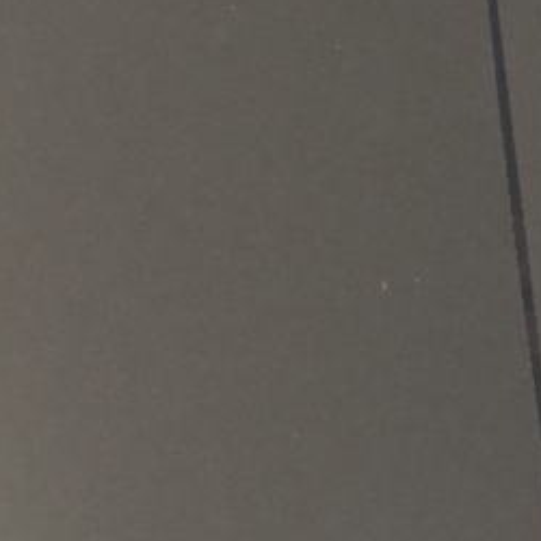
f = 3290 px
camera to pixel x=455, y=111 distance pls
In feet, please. Looks like 6.1 ft.
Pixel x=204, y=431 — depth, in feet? 7.0 ft, roughly.
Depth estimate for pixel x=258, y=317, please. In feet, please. Pixel x=258, y=317 sits about 6.7 ft away.
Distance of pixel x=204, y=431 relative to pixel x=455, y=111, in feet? Roughly 1.2 ft in a straight line.
